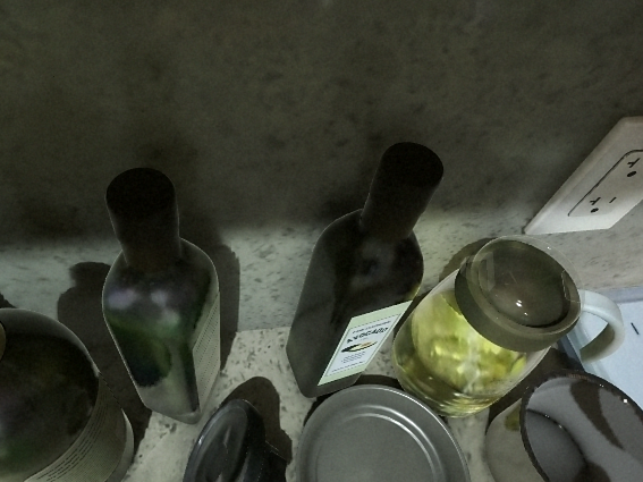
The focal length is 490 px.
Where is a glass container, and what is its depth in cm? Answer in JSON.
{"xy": [495, 330], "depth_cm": 31.8}
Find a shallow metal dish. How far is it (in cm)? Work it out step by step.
Position in the image: (361, 444)
Opposite edges: (296, 463), (466, 463)
Span in pixels = 466 - 296 = 170 px
Actual span ≈ 13.3 cm
Distance = focal length * actual span / span in pixels = 490 * 13.3 / 170 = 38.3 cm
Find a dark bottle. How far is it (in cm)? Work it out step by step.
Position in the image: (322, 353)
Opposite edges: (301, 289), (393, 328)
Span in pixels = sqrt((393 - 301)^2 + (328 - 289)^2) = 100 px
Actual span ≈ 6.7 cm
Distance = focal length * actual span / span in pixels = 490 * 6.7 / 100 = 32.8 cm
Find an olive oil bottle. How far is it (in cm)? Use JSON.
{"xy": [17, 409], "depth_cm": 22.3}
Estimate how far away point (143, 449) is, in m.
0.40
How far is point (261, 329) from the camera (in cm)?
46.7
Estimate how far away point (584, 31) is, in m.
0.23
